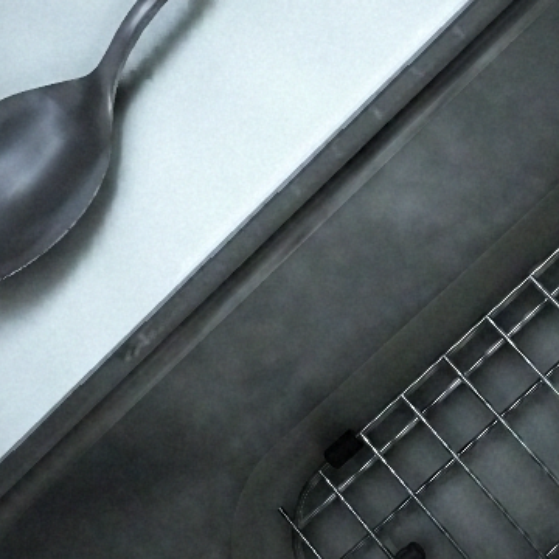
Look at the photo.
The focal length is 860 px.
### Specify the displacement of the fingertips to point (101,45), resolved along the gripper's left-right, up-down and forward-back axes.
6.7 cm to the left, 2.4 cm up and 13.0 cm forward, relative to the hand.

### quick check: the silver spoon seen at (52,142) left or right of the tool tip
Looks like left.

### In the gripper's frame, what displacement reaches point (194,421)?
Using the gripper's own axes, the move from the fingertips to point (194,421) is 6.0 cm to the left, 9.6 cm down and 15.6 cm forward.

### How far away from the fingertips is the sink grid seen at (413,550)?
About 32.1 cm straight-line.

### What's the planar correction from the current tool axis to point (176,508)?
You'd go 7.9 cm to the left and 15.8 cm down.

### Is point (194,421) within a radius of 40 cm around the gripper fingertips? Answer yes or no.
yes

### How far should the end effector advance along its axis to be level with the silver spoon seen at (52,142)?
About 12.1 cm, forward only.

